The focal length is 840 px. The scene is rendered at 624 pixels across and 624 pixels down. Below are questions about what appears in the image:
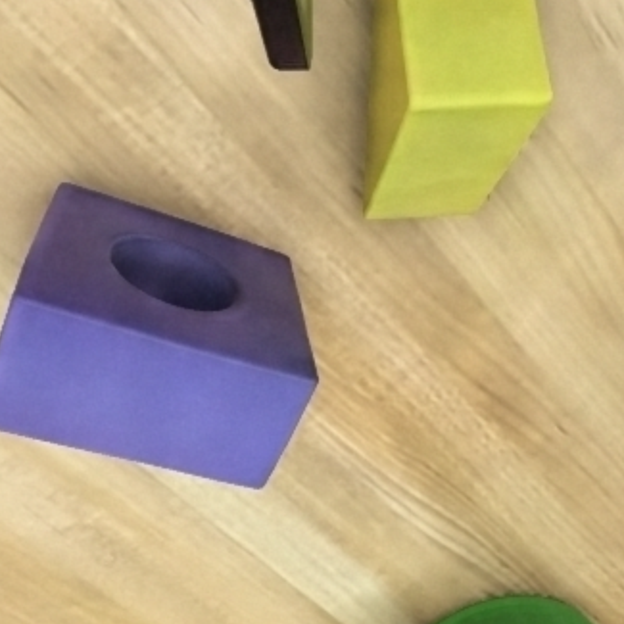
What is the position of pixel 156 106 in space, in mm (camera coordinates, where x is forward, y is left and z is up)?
(250, 46, 62)

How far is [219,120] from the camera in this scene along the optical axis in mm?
254

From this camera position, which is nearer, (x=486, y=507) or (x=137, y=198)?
(x=137, y=198)

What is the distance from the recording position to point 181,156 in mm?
258

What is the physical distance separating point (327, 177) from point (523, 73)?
77 millimetres

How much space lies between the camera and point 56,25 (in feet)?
0.772

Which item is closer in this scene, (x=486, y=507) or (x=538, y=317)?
(x=538, y=317)

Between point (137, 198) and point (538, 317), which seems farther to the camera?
point (538, 317)

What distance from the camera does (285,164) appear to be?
264 mm

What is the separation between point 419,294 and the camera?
0.293 m

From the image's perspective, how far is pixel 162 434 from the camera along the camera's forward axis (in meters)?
0.212

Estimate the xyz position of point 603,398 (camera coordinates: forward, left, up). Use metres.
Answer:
(0.326, -0.113, -0.033)

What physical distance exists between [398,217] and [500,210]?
36 millimetres

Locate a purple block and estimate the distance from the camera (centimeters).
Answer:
(171,300), 25.7 centimeters

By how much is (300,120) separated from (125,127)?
2.08 inches

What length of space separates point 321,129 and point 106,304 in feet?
0.312

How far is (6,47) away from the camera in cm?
23.6

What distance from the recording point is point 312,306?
289mm
